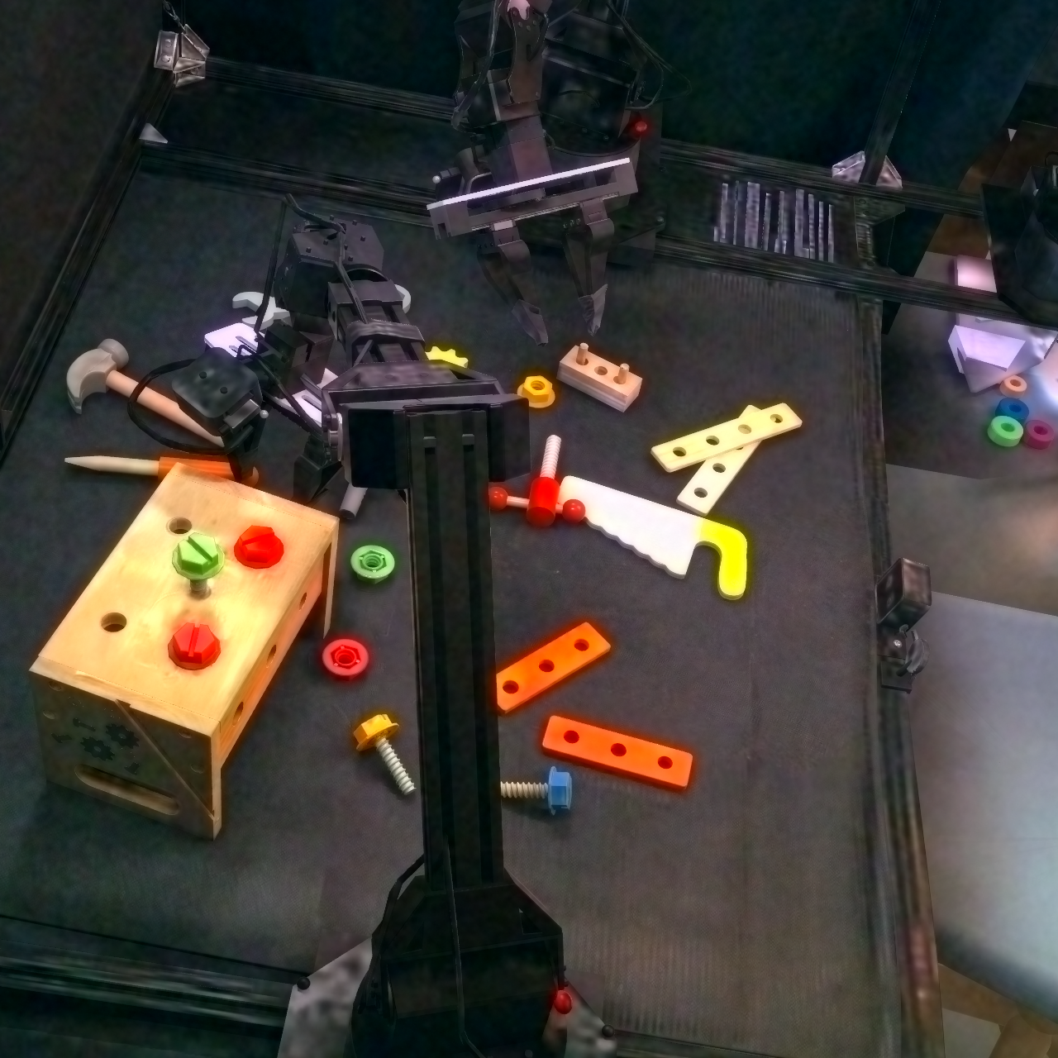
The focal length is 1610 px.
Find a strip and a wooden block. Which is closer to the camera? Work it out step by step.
Strip: pixel (590, 753), depth ≈ 117.8 cm
Wooden block: pixel (583, 373), depth ≈ 143.9 cm
Depths: 117.8 < 143.9
Closer to the camera: strip
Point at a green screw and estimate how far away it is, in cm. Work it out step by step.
Pixel: (201, 562)
Edge pixels: (183, 539), (212, 577)
Size in pixels = √((212 - 183)² + (577 - 539)²) = 48 px
Actual size ≈ 3.1 cm
Depth = focal length × actual size / size in pixels = 1610 × 3.1 / 48 = 104.0 cm
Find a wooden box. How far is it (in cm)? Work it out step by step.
Pixel: (87, 686)
Edge pixels: (97, 799), (264, 491)
Size in pixels = √((264 - 97)² + (799 - 491)²) = 350 px
Actual size ≈ 23.9 cm
Depth = focal length × actual size / size in pixels = 1610 × 23.9 / 350 = 109.9 cm
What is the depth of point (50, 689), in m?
1.019
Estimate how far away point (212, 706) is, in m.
1.013
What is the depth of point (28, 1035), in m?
0.986
